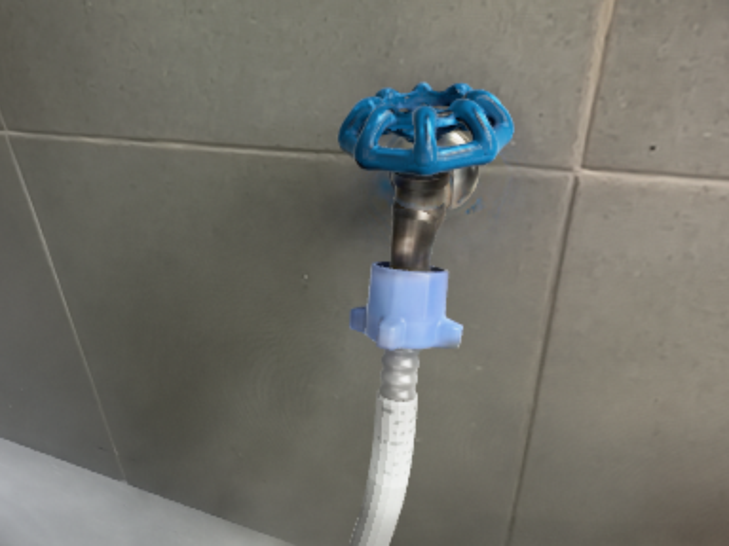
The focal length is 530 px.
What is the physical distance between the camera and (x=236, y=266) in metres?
0.32

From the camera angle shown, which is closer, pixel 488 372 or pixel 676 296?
pixel 676 296

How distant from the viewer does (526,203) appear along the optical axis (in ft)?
0.82

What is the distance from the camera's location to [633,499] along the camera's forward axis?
0.31 metres

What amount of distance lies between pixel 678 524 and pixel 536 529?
0.260 ft

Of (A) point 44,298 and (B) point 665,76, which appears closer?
(B) point 665,76

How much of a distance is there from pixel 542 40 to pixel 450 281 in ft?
0.39

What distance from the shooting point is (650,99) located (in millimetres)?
215

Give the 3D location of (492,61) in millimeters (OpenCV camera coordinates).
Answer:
(53, -88, 226)

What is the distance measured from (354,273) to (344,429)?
12.3 cm

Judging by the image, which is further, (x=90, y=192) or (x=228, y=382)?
(x=228, y=382)

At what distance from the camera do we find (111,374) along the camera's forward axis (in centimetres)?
42.6

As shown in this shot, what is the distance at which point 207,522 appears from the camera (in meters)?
0.51

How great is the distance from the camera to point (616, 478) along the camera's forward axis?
30.8 centimetres

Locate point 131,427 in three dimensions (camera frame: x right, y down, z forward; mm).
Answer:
(-205, 136, 453)

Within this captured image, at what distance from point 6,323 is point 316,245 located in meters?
0.33

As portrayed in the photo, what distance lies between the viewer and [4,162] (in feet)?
1.15
